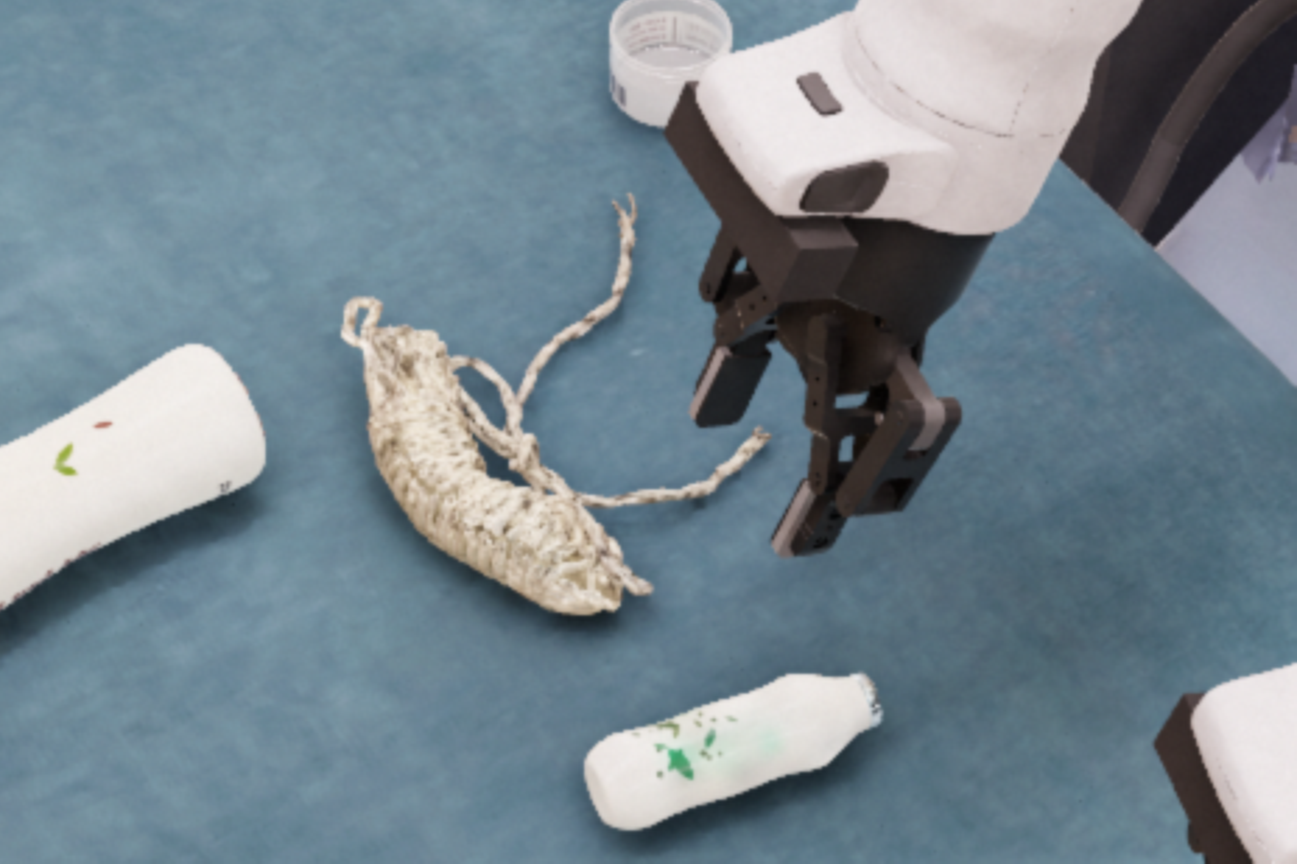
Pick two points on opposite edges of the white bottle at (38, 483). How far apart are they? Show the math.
Real size ≈ 5.4 cm
Opposite edges: (17, 440), (76, 559)
Apparent size = √((76 − 17)² + (559 − 440)²) = 133 px
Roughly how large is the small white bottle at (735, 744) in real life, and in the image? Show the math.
Real size ≈ 11.5 cm
Opposite edges: (589, 794), (865, 700)
Apparent size = √((865 − 589)² + (794 − 700)²) = 292 px
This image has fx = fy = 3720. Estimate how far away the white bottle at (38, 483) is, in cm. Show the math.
Distance from the camera = focal length × real size ÷ apparent size = 3720 × 5.4 ÷ 133 = 151.0 cm
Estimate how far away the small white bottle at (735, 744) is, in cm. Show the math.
Distance from the camera = focal length × real size ÷ apparent size = 3720 × 11.5 ÷ 292 = 146.5 cm
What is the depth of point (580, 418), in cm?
160.6
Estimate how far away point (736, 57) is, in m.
1.307
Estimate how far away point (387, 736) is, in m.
1.494
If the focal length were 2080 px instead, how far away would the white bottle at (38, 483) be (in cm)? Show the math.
Distance from the camera = focal length × real size ÷ apparent size = 2080 × 5.4 ÷ 133 = 84.5 cm
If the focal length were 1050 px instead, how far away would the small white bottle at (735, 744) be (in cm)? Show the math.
Distance from the camera = focal length × real size ÷ apparent size = 1050 × 11.5 ÷ 292 = 41.4 cm
